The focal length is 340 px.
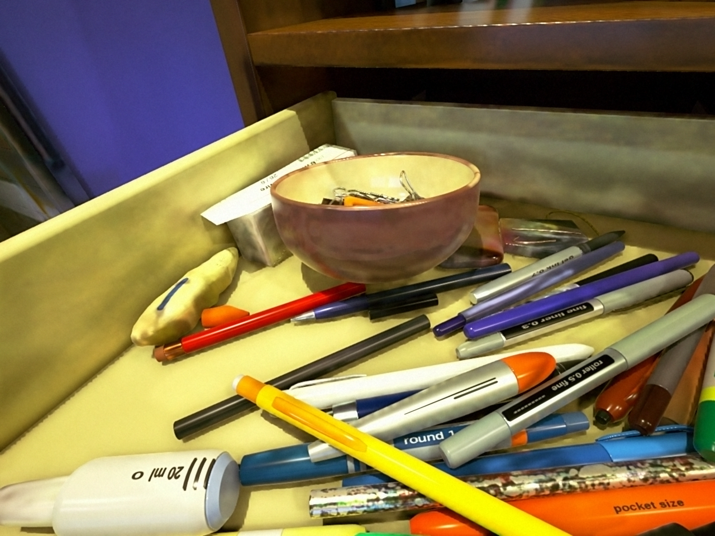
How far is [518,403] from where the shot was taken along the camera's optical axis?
4.62 inches

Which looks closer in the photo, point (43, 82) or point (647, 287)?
point (647, 287)

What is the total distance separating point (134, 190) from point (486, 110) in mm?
217

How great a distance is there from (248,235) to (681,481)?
21.5cm

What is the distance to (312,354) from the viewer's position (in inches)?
6.50

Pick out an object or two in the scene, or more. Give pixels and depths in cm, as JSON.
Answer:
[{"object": "black cap", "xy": [416, 301], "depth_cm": 17.6}, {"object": "dark grey pen", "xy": [419, 326], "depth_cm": 16.4}, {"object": "rollerball pen", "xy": [566, 388], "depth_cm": 11.9}, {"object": "speckled pencil", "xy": [668, 472], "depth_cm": 10.2}, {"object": "yellow pencil", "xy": [514, 523], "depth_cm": 8.6}]

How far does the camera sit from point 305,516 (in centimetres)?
11.4

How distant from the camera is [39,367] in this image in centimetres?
14.6

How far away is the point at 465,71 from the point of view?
481 mm

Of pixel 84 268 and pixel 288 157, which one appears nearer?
pixel 84 268

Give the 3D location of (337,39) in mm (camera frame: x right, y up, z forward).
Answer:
(-12, 131, 192)

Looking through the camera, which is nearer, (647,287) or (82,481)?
(82,481)

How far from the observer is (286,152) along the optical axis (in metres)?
0.247

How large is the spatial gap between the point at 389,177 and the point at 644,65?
0.137 meters

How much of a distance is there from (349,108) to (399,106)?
0.145 feet

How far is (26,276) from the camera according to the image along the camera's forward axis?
0.134 m

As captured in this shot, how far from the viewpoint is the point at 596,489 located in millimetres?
102

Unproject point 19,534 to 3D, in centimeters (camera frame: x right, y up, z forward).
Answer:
(-11.9, -9.3, 11.8)
